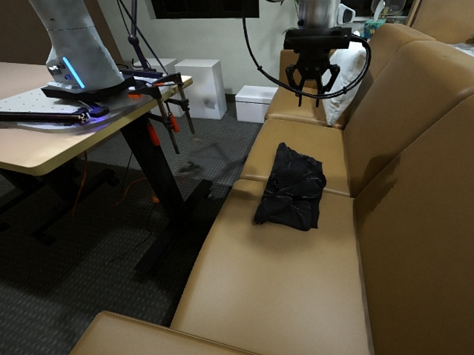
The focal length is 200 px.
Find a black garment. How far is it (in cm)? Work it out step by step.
Location: (297, 180)
Endpoints: (267, 182), (322, 193)
Span in the image = √((322 − 267)² + (193 − 182)²) = 56 px
Actual span ≈ 21.3 cm
Depth = focal length × actual span / span in the image = 200 × 21.3 / 56 = 76.1 cm
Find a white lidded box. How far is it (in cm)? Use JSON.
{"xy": [259, 113], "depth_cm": 208.8}
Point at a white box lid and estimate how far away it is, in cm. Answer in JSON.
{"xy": [262, 96], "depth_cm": 199.5}
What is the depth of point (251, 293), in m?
0.520
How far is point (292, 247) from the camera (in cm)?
61.7
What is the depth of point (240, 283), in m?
0.538
